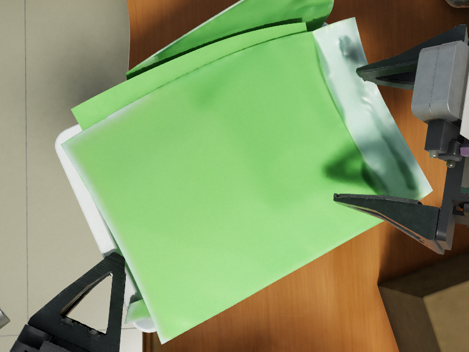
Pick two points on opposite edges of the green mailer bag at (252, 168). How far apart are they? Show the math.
Physical span: about 24.2 cm
Endpoints: (114, 239), (384, 102)
Span in pixels = sqrt((384 - 114)^2 + (239 - 102)^2) = 303 px
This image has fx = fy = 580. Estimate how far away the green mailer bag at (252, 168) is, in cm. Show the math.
Distance = focal length * physical span / span in pixels = 580 * 24.2 / 303 = 46.3 cm
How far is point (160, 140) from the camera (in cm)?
42.1
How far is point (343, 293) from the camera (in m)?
0.577
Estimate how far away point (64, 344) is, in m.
0.407
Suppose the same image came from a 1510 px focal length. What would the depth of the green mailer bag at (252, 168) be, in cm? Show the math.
Distance = focal length * physical span / span in pixels = 1510 * 24.2 / 303 = 120.6 cm
